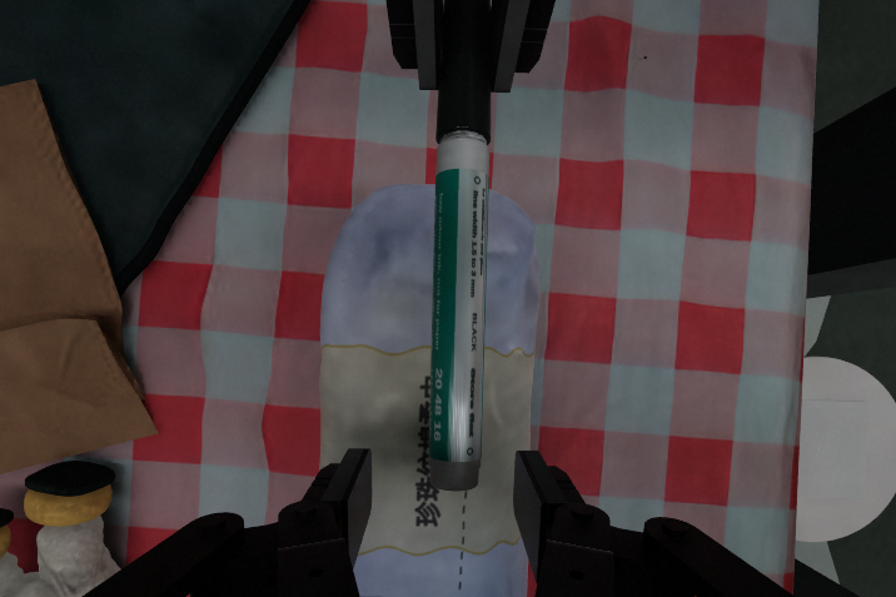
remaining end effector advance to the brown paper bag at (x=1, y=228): 14.6 centimetres
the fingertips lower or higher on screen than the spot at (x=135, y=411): lower
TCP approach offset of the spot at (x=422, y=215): 5.4 centimetres
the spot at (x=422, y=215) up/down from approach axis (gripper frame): 8.6 centimetres up
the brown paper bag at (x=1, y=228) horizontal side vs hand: left
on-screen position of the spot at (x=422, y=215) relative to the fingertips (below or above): above
